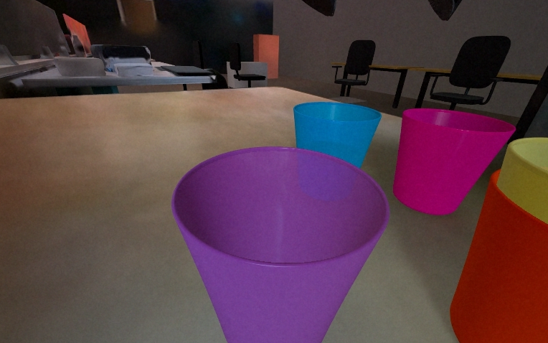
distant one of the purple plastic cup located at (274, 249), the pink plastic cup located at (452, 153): the pink plastic cup
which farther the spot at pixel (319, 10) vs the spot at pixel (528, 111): the spot at pixel (528, 111)
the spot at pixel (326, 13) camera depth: 18.9 centimetres
